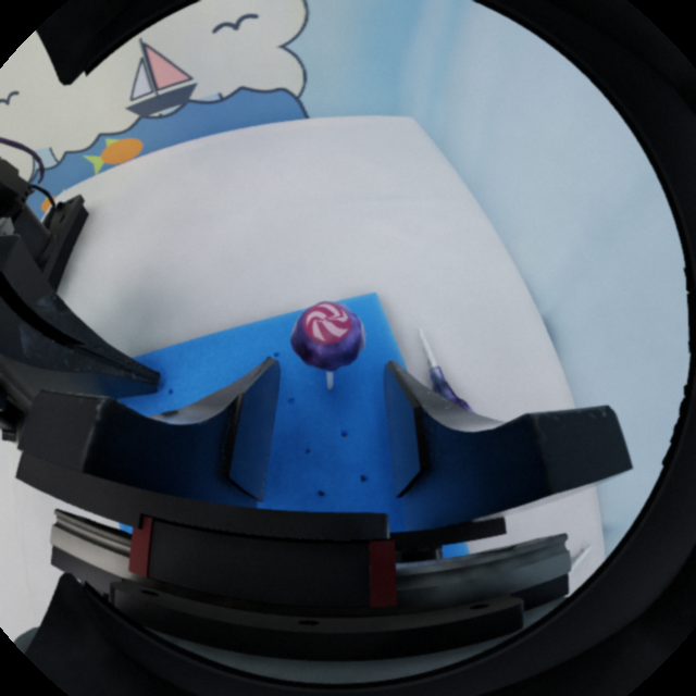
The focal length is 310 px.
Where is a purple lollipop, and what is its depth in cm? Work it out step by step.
Pixel: (327, 325)
Endpoints: (300, 314), (353, 361)
Apparent size = √((353 − 300)² + (361 − 314)²) = 71 px
Real size ≈ 2.6 cm
Distance = focal length × real size / apparent size = 310 × 2.6 / 71 = 11.4 cm
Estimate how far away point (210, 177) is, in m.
0.277
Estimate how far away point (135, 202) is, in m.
0.266
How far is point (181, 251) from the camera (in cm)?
22.8
